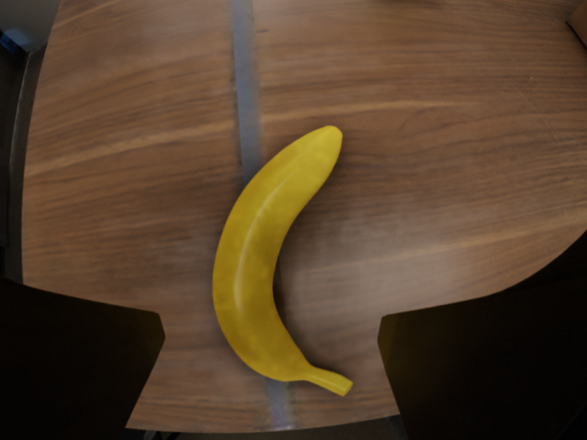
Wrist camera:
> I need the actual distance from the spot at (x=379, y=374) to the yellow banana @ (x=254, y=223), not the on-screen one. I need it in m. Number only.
0.129
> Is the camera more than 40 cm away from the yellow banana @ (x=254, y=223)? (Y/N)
N
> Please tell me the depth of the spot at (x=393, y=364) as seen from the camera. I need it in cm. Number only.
8.9
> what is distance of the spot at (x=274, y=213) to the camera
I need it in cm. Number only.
19.1
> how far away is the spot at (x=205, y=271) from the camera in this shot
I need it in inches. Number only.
8.7
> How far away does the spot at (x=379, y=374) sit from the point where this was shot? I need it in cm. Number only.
20.5
